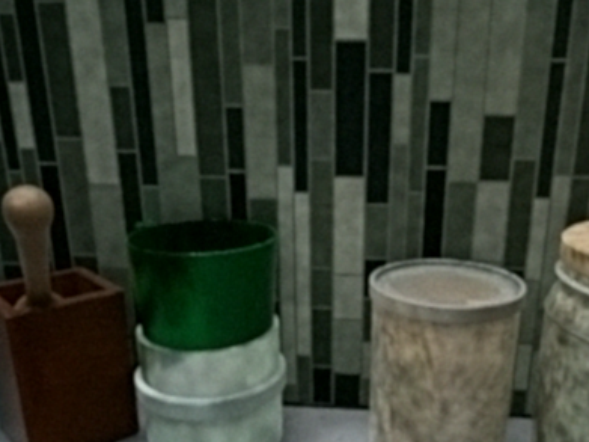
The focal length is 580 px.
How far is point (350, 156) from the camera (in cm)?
45.4
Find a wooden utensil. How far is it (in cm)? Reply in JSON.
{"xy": [27, 213], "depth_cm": 31.7}
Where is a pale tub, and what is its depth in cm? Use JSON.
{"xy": [213, 433], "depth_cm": 41.6}
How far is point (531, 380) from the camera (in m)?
0.501
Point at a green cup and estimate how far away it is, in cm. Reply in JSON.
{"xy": [213, 279], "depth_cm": 38.2}
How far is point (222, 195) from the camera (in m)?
0.472
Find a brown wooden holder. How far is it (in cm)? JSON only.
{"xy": [80, 373], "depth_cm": 43.2}
